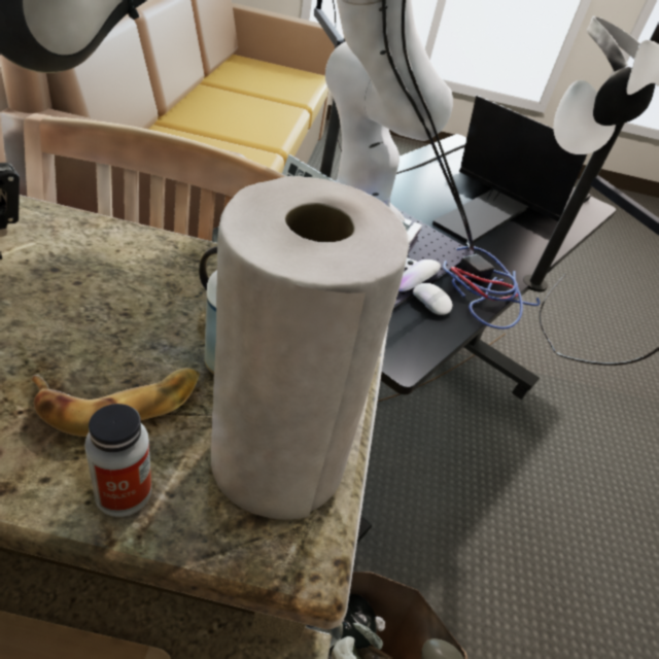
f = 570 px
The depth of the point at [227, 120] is 95.1 inches.
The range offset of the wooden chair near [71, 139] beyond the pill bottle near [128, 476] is 17.8 inches.
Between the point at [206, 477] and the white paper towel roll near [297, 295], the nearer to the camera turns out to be the white paper towel roll near [297, 295].
